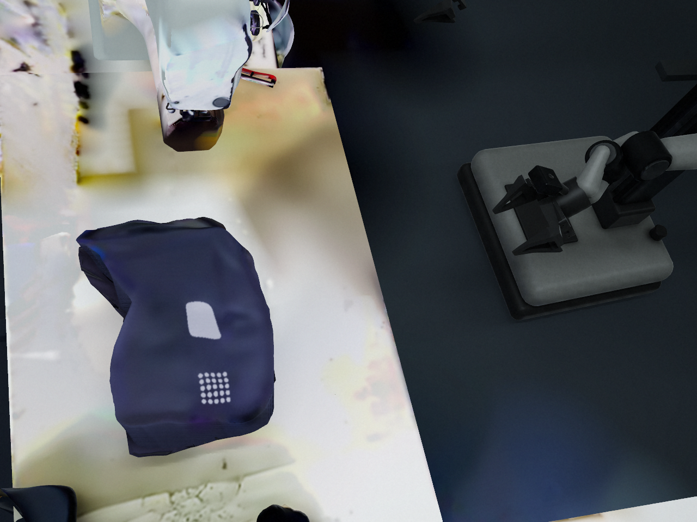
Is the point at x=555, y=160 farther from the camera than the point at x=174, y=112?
yep
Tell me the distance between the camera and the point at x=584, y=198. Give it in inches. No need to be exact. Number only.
44
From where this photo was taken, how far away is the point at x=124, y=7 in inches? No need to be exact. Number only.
37
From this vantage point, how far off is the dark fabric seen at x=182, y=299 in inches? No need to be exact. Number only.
31
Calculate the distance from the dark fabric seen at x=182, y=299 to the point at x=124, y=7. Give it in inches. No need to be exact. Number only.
17
